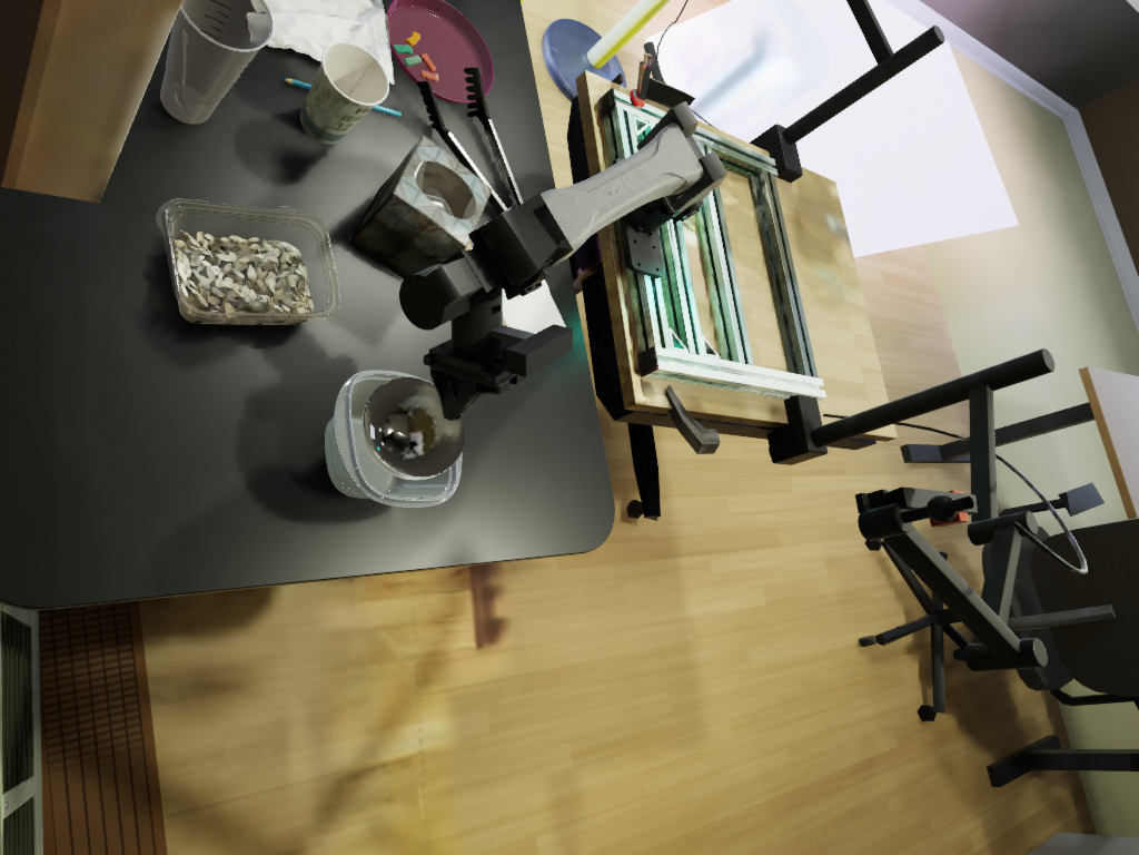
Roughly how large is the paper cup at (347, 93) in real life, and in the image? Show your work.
Real size ≈ 13.0 cm
Edge pixels: (329, 143), (364, 49)
Size in pixels = √((364 − 329)² + (143 − 49)²) = 100 px
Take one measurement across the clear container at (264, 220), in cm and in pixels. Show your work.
Real size ≈ 18.5 cm
Edge pixels: (168, 261), (333, 261)
Size in pixels = 333 − 168 = 165 px
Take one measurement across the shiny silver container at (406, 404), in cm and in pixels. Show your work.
Real size ≈ 12.3 cm
Edge pixels: (374, 391), (447, 470)
Size in pixels = √((447 − 374)² + (470 − 391)²) = 108 px
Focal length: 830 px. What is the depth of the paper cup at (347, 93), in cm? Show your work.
Distance from the camera = focal length × real size / size in pixels = 830 × 13.0 / 100 = 107.9 cm
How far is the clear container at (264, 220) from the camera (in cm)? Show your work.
Distance from the camera = focal length × real size / size in pixels = 830 × 18.5 / 165 = 93.1 cm
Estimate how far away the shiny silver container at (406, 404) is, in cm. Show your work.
Distance from the camera = focal length × real size / size in pixels = 830 × 12.3 / 108 = 94.5 cm
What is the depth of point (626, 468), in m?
2.31
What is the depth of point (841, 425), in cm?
141.7
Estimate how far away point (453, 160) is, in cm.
106.3
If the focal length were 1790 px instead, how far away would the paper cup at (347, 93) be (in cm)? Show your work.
Distance from the camera = focal length × real size / size in pixels = 1790 × 13.0 / 100 = 232.7 cm
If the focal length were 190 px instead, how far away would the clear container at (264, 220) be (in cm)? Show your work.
Distance from the camera = focal length × real size / size in pixels = 190 × 18.5 / 165 = 21.3 cm
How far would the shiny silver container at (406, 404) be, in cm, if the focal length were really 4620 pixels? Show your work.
Distance from the camera = focal length × real size / size in pixels = 4620 × 12.3 / 108 = 526.2 cm
